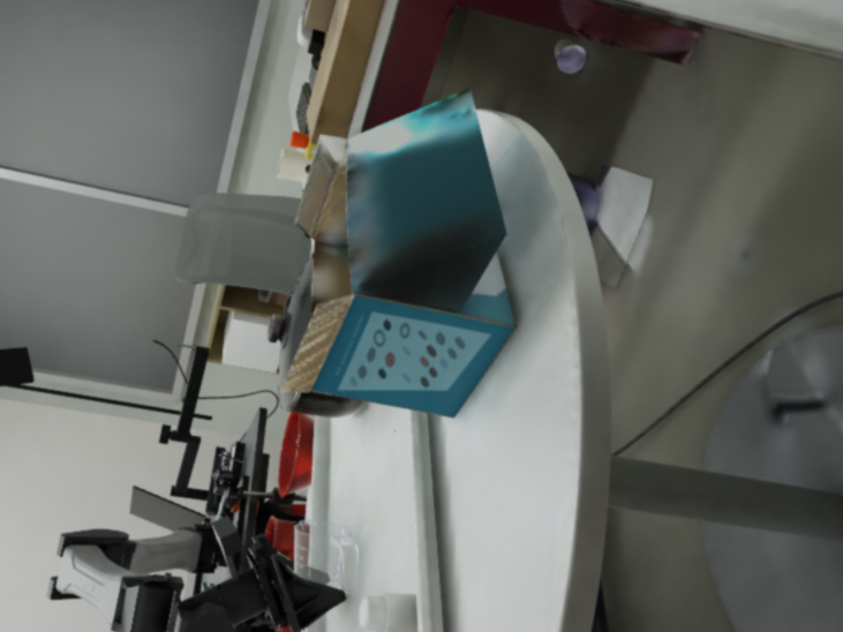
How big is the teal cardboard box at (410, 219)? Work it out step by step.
Physical span ≈ 31.5 cm
Endpoints: (395, 406), (419, 109)
Apparent span = √((419 − 395)² + (406 − 109)²) = 298 px
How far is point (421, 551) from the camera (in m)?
0.716
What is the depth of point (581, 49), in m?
2.231
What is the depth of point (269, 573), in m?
1.004
